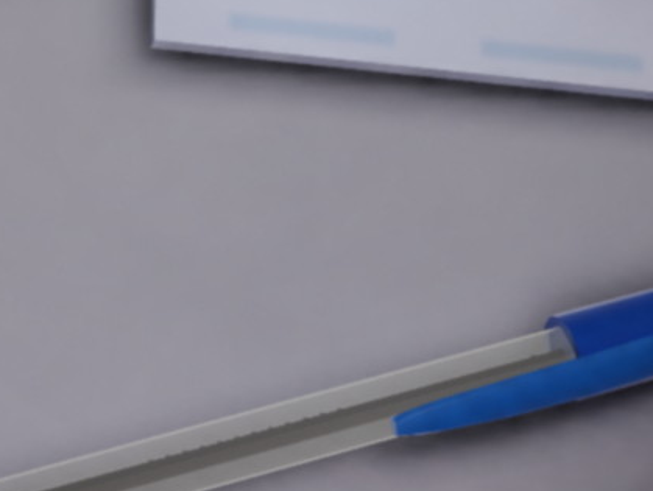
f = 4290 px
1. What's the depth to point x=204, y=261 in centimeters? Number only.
52.8
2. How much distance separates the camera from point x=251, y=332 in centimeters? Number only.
52.5
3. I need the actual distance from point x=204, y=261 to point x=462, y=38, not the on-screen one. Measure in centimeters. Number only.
4.5
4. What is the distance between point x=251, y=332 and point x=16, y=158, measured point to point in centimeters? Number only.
3.6
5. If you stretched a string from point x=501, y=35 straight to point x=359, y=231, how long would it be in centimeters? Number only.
3.2
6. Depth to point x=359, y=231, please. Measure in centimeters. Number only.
53.4
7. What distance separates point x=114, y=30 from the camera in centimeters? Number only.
53.7
